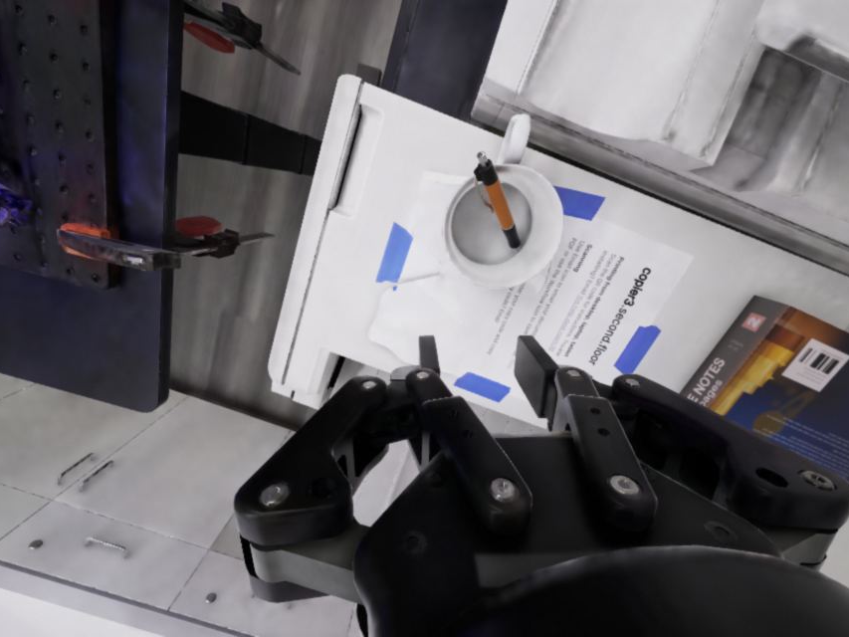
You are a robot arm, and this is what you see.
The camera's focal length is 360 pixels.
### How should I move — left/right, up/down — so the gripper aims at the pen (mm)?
49 millimetres to the right / 53 millimetres up

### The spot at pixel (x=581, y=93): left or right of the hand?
right

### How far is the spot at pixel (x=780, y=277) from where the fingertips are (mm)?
383 millimetres

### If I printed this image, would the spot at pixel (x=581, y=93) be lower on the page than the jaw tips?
no

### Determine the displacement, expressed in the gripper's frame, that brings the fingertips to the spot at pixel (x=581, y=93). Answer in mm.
110 millimetres to the right / 148 millimetres up / 168 millimetres forward

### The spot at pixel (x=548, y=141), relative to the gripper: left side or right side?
right

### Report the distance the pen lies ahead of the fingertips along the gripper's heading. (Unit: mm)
143 millimetres

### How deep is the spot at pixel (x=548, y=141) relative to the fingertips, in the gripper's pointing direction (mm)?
241 millimetres

